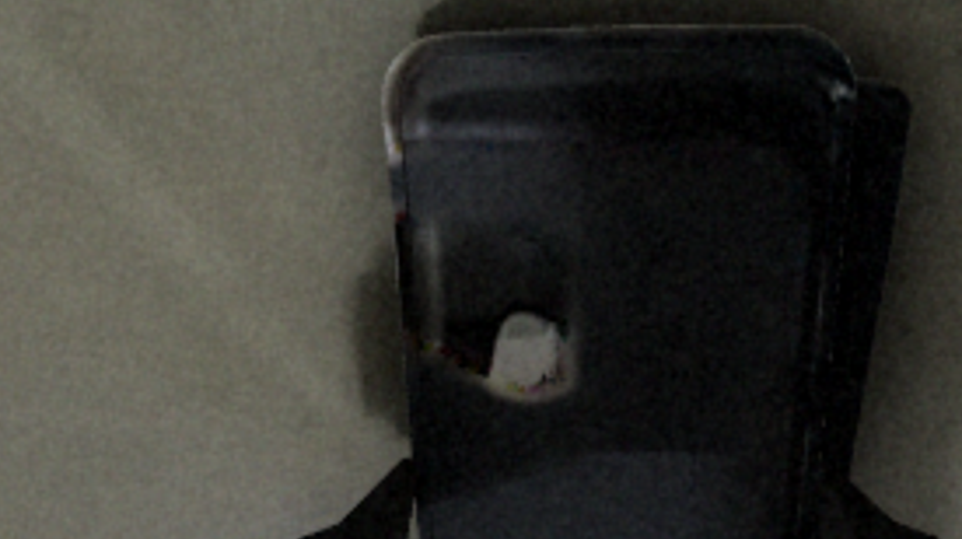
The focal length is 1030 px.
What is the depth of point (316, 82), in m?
0.172
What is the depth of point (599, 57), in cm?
15.3
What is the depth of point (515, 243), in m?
0.165
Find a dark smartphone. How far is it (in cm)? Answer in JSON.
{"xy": [641, 505], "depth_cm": 18.5}
